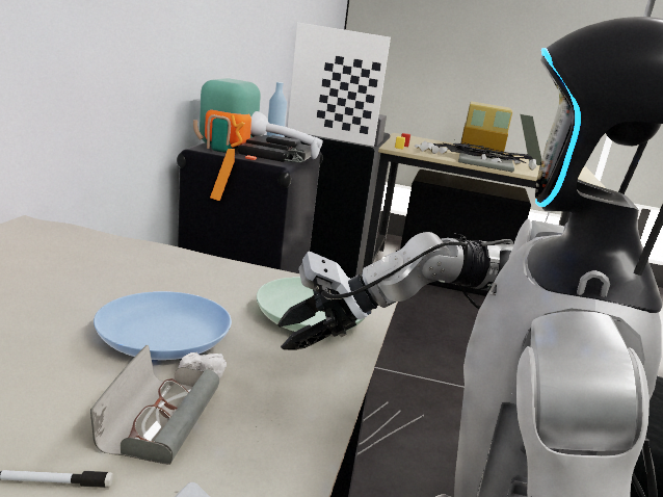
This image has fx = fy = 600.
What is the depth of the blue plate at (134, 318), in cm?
84.5
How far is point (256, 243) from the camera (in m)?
1.850
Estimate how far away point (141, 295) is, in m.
0.957
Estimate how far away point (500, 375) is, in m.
0.475
